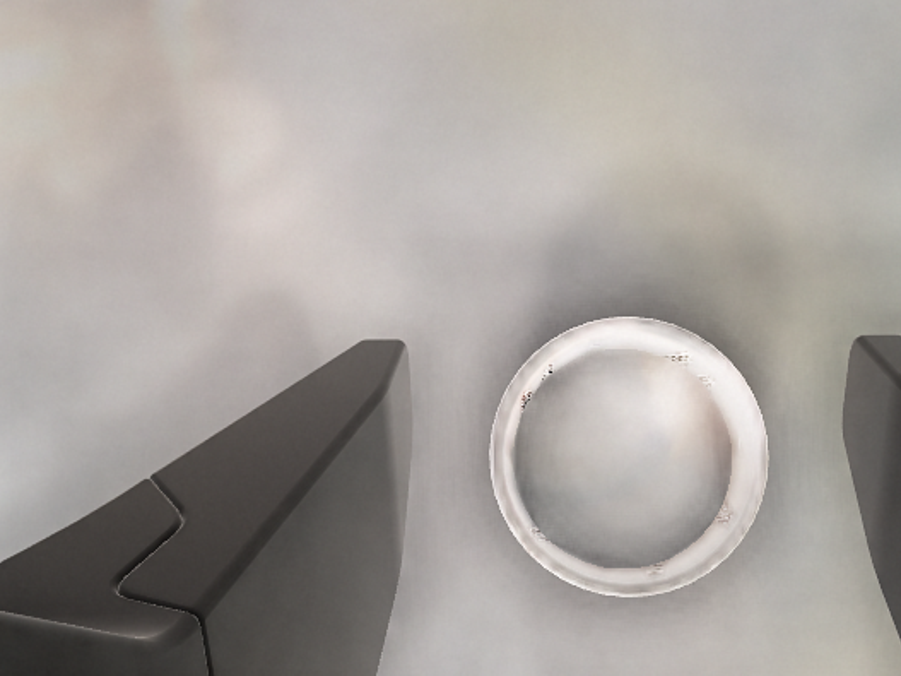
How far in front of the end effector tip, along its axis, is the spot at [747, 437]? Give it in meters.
0.009 metres

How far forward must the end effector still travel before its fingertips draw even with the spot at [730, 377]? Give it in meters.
0.010 metres

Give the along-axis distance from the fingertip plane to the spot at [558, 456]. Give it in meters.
0.017 metres

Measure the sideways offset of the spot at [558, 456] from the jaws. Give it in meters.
left by 0.006 metres

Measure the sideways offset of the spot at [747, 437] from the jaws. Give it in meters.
right by 0.013 metres

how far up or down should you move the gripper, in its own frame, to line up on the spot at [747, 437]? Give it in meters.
down by 0.011 metres

